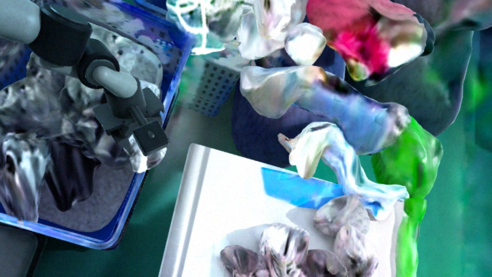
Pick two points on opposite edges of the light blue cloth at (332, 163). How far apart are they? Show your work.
True size: about 26.8 cm
Edges: (299, 134), (389, 214)
Apparent size = sqrt((389 - 299)^2 + (214 - 134)^2) = 120 px
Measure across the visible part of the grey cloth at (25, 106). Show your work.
True size: about 11.0 cm
Edges: (5, 87), (40, 120)
Apparent size = sqrt((40 - 5)^2 + (120 - 87)^2) = 48 px
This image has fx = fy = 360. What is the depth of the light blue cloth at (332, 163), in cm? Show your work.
Depth = focal length * true size / apparent size = 360 * 26.8 / 120 = 80.4 cm
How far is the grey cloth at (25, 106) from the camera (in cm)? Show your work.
Depth = focal length * true size / apparent size = 360 * 11.0 / 48 = 82.5 cm
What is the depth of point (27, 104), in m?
0.81
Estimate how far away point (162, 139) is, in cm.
54.3
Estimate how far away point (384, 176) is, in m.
0.93
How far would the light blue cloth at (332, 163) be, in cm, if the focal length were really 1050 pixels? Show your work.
Depth = focal length * true size / apparent size = 1050 * 26.8 / 120 = 234.5 cm
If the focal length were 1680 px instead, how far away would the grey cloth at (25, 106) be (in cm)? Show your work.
Depth = focal length * true size / apparent size = 1680 * 11.0 / 48 = 385.0 cm
